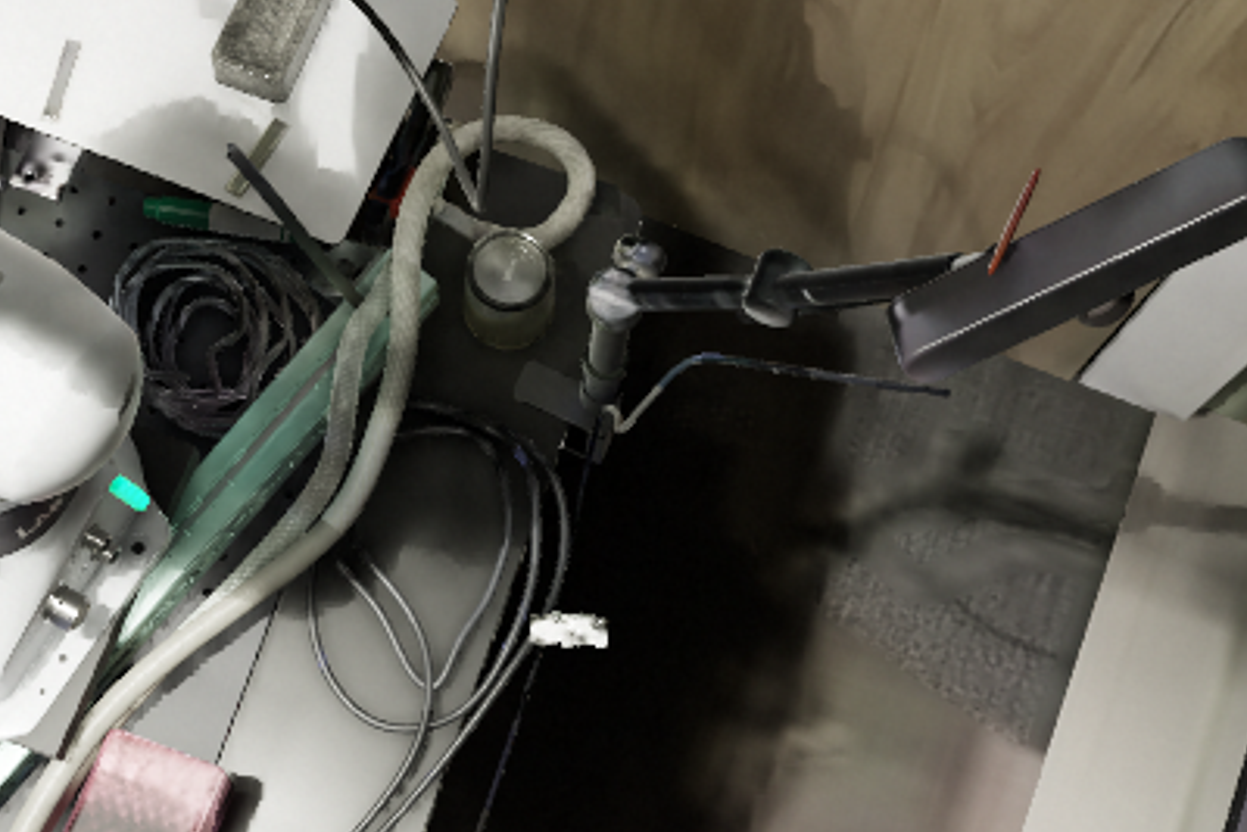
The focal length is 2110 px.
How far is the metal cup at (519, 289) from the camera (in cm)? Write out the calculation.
Actual size ≈ 5.7 cm
Opposite edges: (465, 289), (554, 289)
Size in pixels = 554 - 465 = 89 px
Distance = focal length · actual size / size in pixels = 2110 · 5.7 / 89 = 135.1 cm
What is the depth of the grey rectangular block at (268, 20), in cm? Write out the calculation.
Actual size ≈ 5.6 cm
Opposite edges: (234, 4), (314, 42)
Size in pixels = √((314 - 234)² + (42 - 4)²) = 89 px
Distance = focal length · actual size / size in pixels = 2110 · 5.6 / 89 = 132.8 cm
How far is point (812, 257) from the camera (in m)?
2.30
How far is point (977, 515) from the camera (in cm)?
231.7
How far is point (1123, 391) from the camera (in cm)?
235.0
